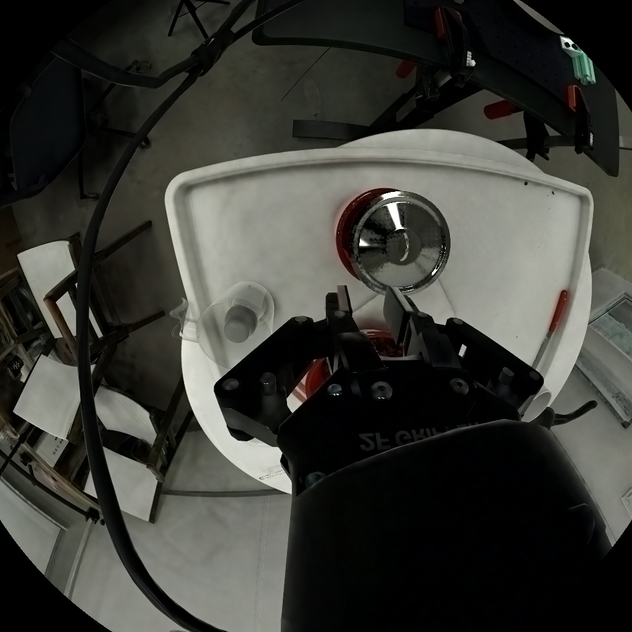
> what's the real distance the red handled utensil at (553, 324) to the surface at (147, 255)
1419 millimetres.
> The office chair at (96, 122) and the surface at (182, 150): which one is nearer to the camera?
The office chair at (96, 122).
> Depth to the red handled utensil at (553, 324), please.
347 millimetres.
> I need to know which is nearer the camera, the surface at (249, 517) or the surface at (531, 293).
The surface at (531, 293).
